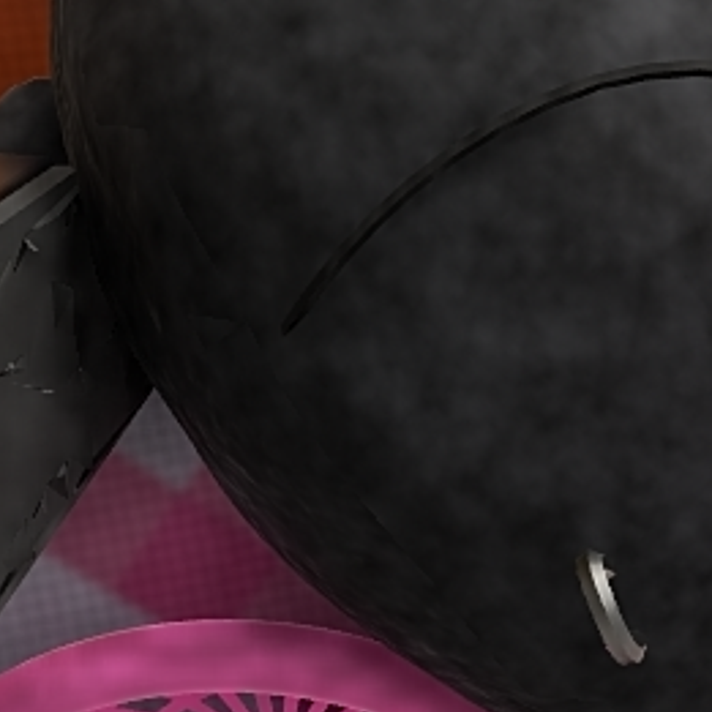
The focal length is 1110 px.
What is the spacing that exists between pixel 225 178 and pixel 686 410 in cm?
3.1

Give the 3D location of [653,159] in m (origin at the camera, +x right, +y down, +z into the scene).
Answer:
(0.017, -0.011, 0.062)

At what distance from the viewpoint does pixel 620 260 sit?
63 mm

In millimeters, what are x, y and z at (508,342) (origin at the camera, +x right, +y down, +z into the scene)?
(9, -1, 66)

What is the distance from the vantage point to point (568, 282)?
0.064 m

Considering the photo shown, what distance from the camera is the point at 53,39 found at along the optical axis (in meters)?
0.081

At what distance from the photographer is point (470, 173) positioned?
0.206 feet

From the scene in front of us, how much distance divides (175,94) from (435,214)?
1.8 cm

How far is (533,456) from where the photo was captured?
0.067 m

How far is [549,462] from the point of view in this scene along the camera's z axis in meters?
0.067

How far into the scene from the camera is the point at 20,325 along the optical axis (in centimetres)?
7.3

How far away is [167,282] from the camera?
0.244 ft
